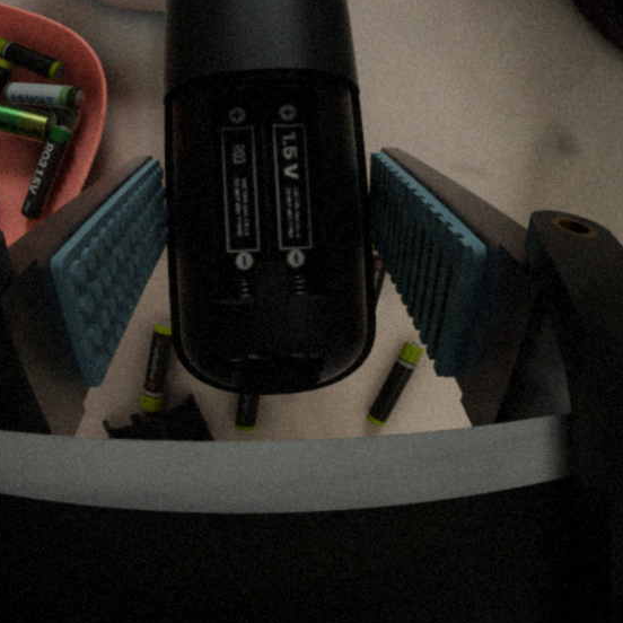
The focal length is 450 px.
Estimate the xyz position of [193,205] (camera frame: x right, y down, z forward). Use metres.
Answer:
(-0.026, -0.023, 0.094)

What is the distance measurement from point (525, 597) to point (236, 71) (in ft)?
0.324

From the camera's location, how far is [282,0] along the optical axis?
0.085 metres

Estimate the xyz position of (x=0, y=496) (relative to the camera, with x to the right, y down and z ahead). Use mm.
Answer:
(-17, 11, 20)

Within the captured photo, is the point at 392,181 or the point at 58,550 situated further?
the point at 392,181

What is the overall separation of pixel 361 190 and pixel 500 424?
9.2 cm

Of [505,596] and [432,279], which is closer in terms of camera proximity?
[505,596]

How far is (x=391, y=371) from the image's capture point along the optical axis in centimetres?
21.3

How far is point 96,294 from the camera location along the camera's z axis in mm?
60

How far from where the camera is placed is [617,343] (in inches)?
1.02

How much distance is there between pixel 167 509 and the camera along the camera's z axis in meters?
0.022

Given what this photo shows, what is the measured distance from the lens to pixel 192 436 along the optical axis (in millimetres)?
201

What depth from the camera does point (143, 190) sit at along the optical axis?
0.279 feet

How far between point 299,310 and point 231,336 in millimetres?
16

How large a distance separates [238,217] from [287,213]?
1.2cm

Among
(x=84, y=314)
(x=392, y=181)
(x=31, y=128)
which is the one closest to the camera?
(x=84, y=314)

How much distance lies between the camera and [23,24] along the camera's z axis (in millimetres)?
144

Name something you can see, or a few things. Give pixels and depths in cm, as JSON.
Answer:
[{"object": "black remote control", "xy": [252, 327], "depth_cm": 9.6}]
